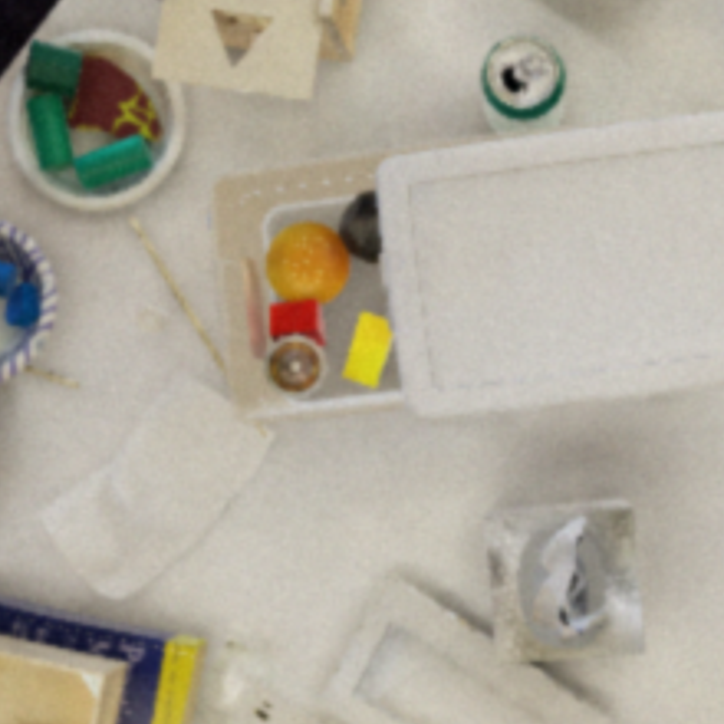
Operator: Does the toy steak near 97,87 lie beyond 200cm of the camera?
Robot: No
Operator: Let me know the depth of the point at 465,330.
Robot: 115.8cm, roughly.
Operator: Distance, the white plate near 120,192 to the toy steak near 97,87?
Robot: They're about 9.2cm apart.
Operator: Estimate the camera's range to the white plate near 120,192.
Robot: It's roughly 130.5cm from the lens.
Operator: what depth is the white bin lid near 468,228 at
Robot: About 115.8cm from the camera.
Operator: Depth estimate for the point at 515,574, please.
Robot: I'd say 114.1cm.
